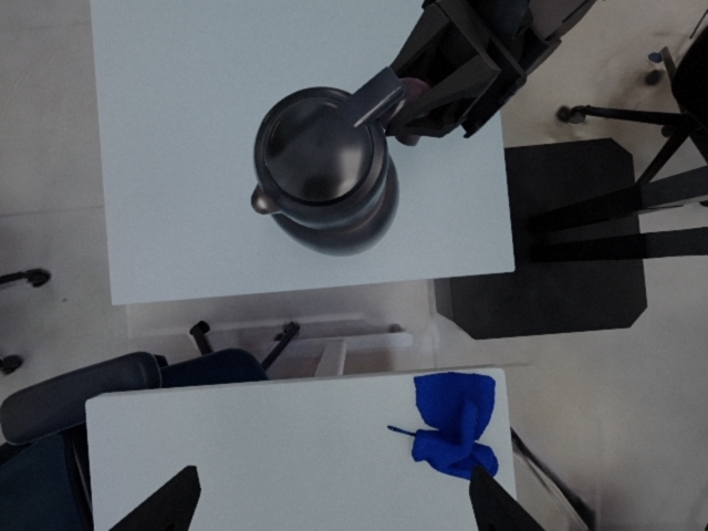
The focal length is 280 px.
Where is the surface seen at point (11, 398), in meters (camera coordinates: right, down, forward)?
(-0.562, 0.219, 0.453)

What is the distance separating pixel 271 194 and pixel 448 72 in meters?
0.19

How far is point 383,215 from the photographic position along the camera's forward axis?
0.772 feet

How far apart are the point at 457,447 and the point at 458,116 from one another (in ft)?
1.23

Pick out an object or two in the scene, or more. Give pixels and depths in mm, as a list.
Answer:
- dark grey thermos jug (381,198): 232 mm
- blue cloth (467,406): 347 mm

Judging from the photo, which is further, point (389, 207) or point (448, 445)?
point (448, 445)

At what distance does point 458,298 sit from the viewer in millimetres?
883

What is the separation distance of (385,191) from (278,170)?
0.301ft

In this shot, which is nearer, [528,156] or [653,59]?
[528,156]

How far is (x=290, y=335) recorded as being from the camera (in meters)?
1.05

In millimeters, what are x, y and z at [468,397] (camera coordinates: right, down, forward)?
(148, 170, 356)

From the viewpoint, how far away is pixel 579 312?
34.34 inches

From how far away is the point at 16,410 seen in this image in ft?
1.48

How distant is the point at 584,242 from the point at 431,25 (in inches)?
27.54

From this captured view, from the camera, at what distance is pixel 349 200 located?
0.612 feet

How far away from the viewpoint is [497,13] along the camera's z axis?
19.7 cm

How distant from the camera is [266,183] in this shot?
18.8 cm

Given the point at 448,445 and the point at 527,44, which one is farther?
the point at 448,445
